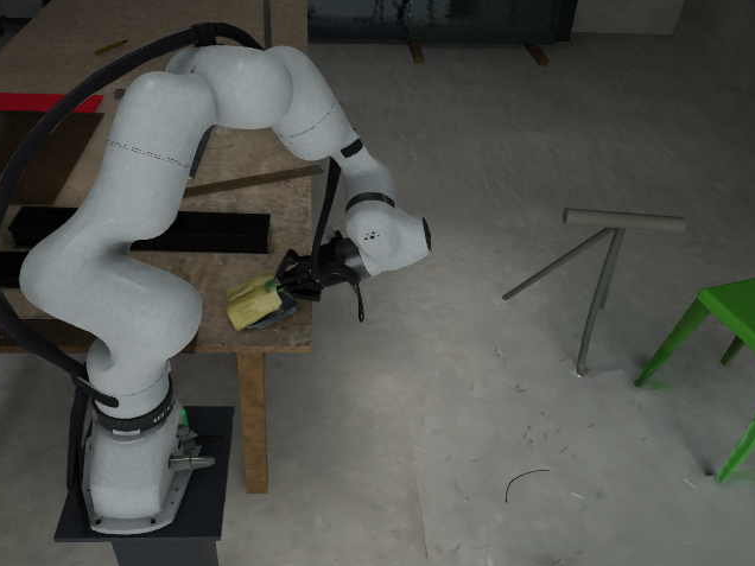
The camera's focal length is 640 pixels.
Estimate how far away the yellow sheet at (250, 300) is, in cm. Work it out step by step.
True size ≈ 11.3 cm
Edges: (228, 313), (276, 287)
Size in the image = √((276 - 228)² + (313 - 287)²) = 55 px
Distance = focal length × true size / size in the image = 640 × 11.3 / 55 = 131.5 cm
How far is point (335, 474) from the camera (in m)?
1.923
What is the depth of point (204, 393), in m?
2.142
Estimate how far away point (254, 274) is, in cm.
143.3
